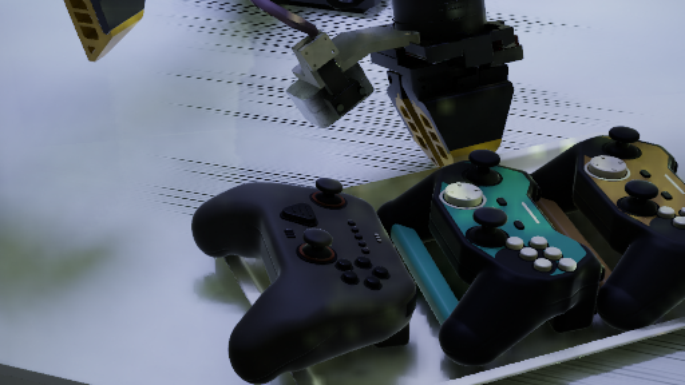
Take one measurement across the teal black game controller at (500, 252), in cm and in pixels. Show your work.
Physical span ≈ 8.0 cm
Opposite edges: (421, 291), (554, 227)
Span in the image = √((554 - 421)² + (291 - 227)²) = 148 px
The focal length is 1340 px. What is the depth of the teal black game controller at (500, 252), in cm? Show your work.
Depth = focal length · physical span / span in the image = 1340 · 8.0 / 148 = 72.4 cm
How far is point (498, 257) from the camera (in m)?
0.692
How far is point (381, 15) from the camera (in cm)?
113.5
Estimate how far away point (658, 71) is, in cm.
100.9
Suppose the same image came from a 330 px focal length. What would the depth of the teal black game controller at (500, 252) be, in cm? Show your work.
Depth = focal length · physical span / span in the image = 330 · 8.0 / 148 = 17.8 cm
